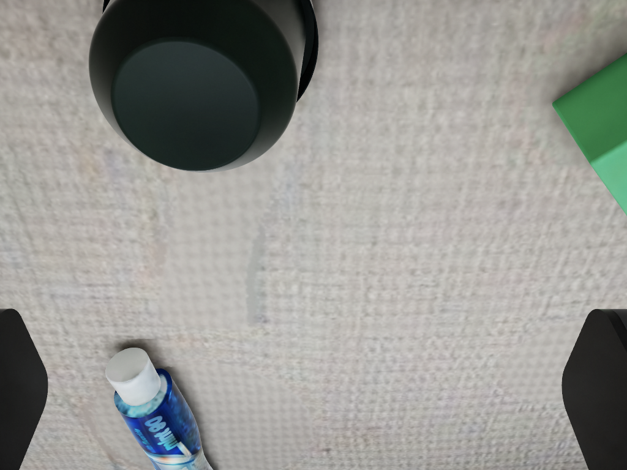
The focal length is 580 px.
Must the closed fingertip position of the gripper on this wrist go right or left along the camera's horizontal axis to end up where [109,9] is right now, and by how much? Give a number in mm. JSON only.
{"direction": "left", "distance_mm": 62}

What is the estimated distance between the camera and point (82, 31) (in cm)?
24.1

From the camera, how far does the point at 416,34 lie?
24.3 cm

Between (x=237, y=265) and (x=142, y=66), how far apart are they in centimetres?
16.6

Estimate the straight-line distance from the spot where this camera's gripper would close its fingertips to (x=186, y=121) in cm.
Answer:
11.3

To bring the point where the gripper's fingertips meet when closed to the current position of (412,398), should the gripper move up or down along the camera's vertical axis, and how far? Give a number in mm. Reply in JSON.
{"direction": "down", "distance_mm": 102}

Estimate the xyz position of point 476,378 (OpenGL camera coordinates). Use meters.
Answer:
(0.111, -0.098, -0.399)

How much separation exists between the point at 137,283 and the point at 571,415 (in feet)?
0.927

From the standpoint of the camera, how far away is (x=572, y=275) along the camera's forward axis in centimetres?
33.5

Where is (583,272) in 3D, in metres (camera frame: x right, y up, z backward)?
(0.154, -0.021, -0.334)

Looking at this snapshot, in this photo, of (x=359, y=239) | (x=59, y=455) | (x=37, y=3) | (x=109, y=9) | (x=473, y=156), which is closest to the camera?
(x=109, y=9)

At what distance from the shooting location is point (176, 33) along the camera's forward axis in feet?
0.566

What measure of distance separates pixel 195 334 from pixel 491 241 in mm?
187

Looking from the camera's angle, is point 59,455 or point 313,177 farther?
point 59,455

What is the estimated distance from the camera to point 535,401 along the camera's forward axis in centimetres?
41.8

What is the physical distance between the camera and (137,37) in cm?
17.5

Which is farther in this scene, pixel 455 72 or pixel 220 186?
pixel 220 186

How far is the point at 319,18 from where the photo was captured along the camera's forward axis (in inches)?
9.37

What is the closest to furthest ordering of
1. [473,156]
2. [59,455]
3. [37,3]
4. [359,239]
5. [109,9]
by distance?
[109,9]
[37,3]
[473,156]
[359,239]
[59,455]

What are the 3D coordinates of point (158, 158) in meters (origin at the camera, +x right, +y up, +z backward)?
(-0.053, 0.026, -0.199)

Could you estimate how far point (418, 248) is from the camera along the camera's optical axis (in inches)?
12.64

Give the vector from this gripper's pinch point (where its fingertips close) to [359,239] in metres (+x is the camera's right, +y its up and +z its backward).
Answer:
(0.026, 0.011, -0.220)

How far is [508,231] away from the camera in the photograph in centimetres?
31.3

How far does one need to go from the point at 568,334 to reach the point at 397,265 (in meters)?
0.129

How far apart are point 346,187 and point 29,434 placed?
219 mm

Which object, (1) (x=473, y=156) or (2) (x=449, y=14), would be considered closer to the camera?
(2) (x=449, y=14)

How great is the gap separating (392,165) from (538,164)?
7.1 cm
